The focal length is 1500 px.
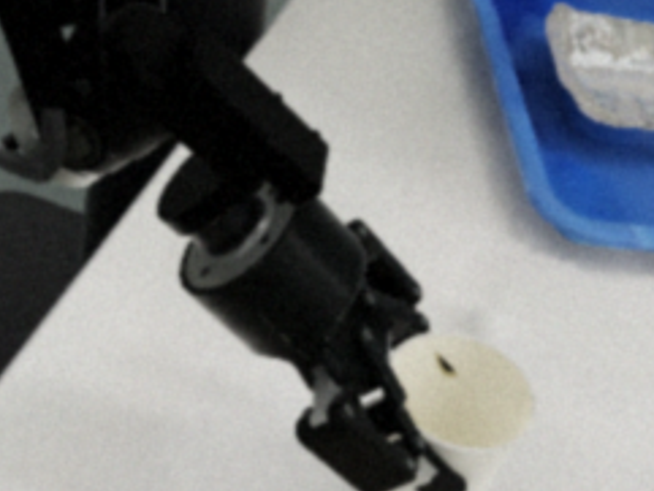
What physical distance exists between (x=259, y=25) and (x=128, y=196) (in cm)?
19.1

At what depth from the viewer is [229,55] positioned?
64.7 cm

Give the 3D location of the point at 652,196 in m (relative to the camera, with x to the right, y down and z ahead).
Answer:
(0.238, -0.036, 1.100)

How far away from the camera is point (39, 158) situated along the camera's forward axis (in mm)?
642

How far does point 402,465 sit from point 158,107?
20.6 centimetres

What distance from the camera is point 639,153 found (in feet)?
3.731

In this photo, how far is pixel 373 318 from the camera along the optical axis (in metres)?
0.745

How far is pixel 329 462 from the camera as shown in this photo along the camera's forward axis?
695 mm

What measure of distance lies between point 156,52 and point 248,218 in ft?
0.301

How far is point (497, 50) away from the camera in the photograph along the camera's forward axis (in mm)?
1147

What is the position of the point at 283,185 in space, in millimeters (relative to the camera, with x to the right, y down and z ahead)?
(-19, -26, 654)

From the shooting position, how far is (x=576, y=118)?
1133 mm

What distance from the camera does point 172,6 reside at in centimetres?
112.9
